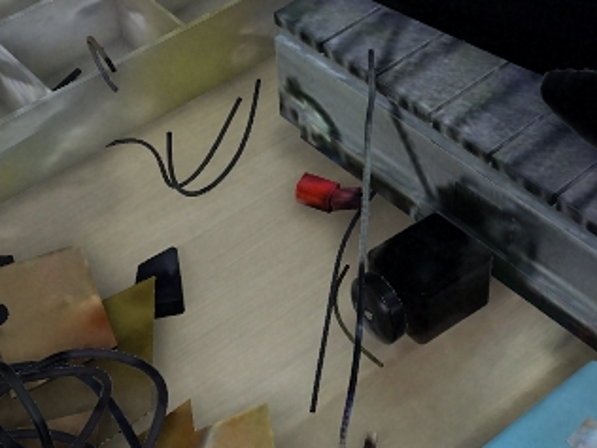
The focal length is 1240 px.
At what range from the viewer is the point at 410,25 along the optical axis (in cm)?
87.2

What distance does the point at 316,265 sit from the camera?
874mm

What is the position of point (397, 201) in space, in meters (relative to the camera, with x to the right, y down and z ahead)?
(0.070, -0.016, 0.881)

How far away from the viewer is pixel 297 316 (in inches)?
33.15

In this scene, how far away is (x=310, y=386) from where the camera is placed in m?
0.801

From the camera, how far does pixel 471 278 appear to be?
0.787 m

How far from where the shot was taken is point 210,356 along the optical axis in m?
0.822

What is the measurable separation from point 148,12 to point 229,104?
0.321ft

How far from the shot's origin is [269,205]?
917 mm

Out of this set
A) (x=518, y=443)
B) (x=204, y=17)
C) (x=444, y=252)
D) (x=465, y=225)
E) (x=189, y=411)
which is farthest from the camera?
(x=204, y=17)

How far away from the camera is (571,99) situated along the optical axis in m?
0.750

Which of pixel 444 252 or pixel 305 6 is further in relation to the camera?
pixel 305 6

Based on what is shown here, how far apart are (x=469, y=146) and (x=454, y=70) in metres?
0.070

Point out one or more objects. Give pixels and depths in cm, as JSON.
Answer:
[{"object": "short red cylinder", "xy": [322, 189], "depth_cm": 89.8}]

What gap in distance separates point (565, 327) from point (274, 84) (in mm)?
337

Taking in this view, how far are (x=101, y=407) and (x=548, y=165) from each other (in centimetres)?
30.8

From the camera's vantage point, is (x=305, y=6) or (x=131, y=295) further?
(x=305, y=6)

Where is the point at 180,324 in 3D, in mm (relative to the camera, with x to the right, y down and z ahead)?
(-80, 68, 842)
